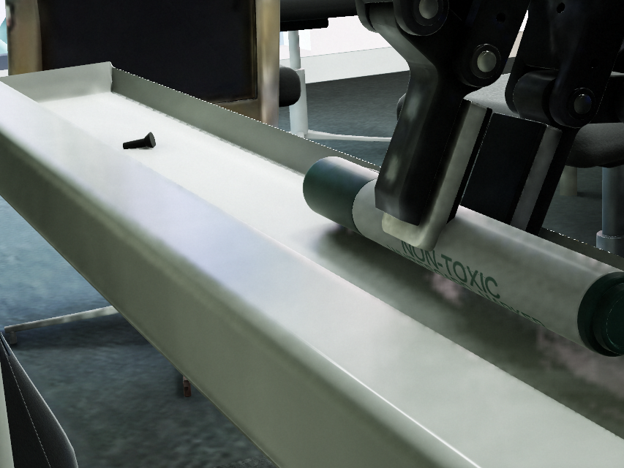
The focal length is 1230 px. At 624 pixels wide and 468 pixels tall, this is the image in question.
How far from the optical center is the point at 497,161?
30.1 centimetres

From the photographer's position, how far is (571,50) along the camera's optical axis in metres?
0.29

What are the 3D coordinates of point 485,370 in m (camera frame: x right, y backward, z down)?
(0.026, -0.181, 0.020)

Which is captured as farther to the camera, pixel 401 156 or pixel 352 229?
pixel 352 229

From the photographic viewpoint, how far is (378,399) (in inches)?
6.86

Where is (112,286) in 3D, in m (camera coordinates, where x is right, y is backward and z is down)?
(-0.048, -0.298, 0.013)

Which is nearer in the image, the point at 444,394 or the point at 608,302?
the point at 444,394

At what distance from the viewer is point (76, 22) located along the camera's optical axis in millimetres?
1880

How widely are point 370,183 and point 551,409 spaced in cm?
16.6

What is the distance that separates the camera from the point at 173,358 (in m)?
0.26

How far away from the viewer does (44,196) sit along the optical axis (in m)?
0.35

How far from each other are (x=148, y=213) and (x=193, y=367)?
5.0 cm

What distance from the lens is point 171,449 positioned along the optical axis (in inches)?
69.27

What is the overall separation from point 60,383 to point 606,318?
1873 mm

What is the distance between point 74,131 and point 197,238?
0.460 ft

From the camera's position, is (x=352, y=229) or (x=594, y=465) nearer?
(x=594, y=465)

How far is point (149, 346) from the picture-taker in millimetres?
2173
